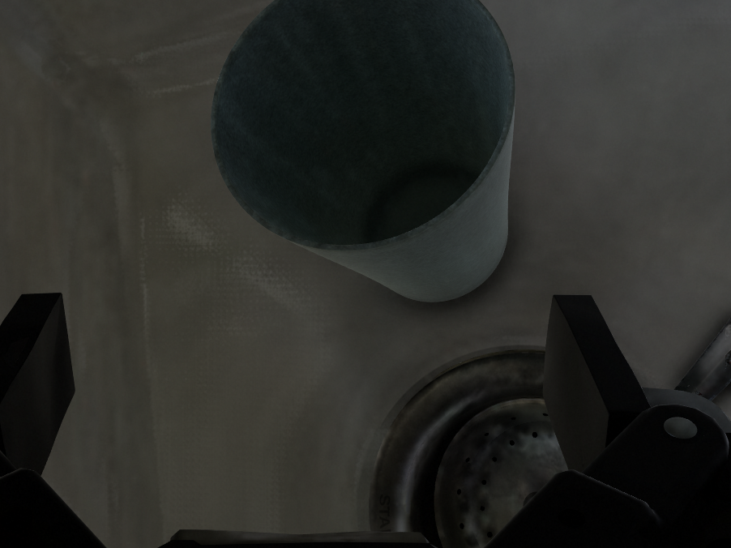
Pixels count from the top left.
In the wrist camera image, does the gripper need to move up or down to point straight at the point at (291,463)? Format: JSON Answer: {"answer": "down"}
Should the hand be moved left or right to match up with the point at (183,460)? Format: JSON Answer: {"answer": "left"}
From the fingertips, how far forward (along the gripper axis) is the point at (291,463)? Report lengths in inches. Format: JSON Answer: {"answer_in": 5.6}
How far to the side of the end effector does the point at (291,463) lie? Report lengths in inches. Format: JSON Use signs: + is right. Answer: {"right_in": -0.3}
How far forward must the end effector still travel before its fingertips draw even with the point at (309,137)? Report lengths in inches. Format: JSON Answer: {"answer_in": 6.3}
